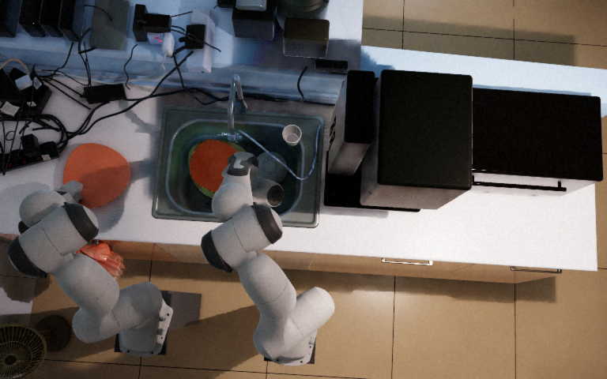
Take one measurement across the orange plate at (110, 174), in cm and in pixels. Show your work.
Physical size ≈ 22.9 cm
Edge pixels: (75, 148), (115, 198)
Size in pixels = √((115 − 75)² + (198 − 148)²) = 64 px
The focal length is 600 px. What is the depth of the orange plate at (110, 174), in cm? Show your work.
Distance = focal length × physical size / size in pixels = 600 × 22.9 / 64 = 214.7 cm
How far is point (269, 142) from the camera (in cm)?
231.9
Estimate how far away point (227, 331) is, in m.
2.87
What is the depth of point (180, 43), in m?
1.95
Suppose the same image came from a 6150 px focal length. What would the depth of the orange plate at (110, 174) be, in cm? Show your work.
Distance = focal length × physical size / size in pixels = 6150 × 22.9 / 64 = 2200.5 cm
